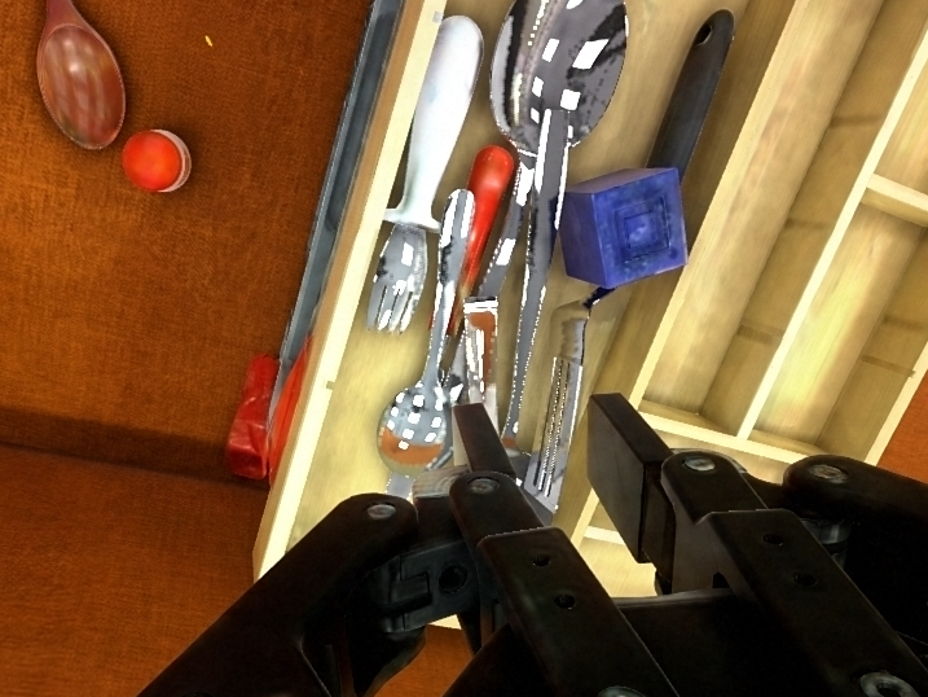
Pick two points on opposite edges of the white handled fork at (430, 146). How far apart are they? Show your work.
Real size ≈ 12.8 cm
Endpoints: (387, 319), (463, 15)
Apparent size = √((463 − 387)² + (319 − 15)²) = 313 px
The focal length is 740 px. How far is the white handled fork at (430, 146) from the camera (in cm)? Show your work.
Depth = focal length × real size ÷ apparent size = 740 × 12.8 ÷ 313 = 30.3 cm
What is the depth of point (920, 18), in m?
0.321
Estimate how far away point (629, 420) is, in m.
0.151
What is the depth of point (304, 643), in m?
0.095
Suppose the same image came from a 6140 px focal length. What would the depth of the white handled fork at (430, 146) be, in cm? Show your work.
Depth = focal length × real size ÷ apparent size = 6140 × 12.8 ÷ 313 = 251.1 cm
